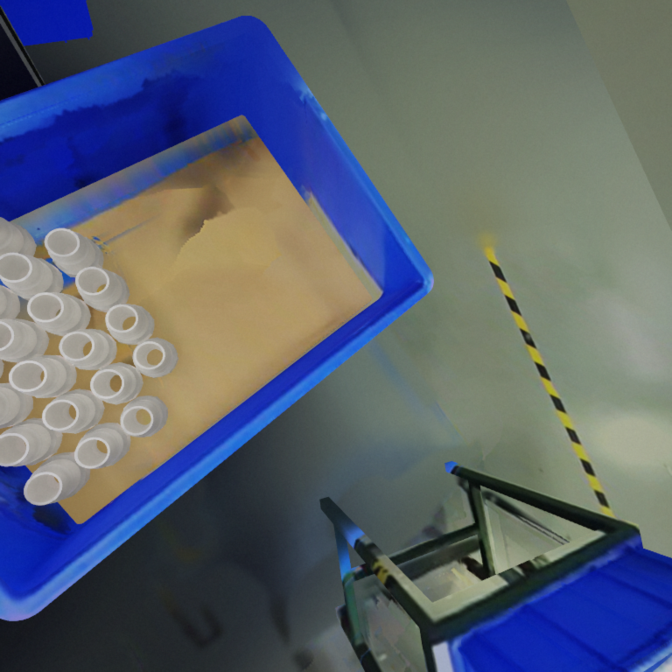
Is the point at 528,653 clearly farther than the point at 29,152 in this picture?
Yes

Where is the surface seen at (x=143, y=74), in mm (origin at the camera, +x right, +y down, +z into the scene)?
(-182, -247, 339)

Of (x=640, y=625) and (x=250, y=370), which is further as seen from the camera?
(x=640, y=625)

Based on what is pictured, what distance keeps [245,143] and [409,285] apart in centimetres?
29.5

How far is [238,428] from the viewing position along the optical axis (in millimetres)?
326

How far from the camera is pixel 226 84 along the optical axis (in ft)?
1.38

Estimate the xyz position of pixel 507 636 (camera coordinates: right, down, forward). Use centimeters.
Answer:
(25.9, 45.5, 54.3)

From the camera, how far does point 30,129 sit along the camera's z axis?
31.5 centimetres

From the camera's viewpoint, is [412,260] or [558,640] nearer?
[412,260]

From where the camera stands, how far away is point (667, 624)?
0.52 meters

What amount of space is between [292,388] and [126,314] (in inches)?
8.12

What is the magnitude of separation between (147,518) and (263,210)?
0.37 m

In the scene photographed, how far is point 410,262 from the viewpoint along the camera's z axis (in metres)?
0.41

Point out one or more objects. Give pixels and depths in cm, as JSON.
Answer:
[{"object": "blue fitting bin", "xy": [74, 126], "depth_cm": 34.0}, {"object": "white fitting", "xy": [151, 428], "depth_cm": 37.2}]

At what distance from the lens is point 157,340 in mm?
384

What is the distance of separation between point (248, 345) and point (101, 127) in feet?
0.89

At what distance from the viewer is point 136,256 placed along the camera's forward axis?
42.4cm

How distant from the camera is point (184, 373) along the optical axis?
0.43 m
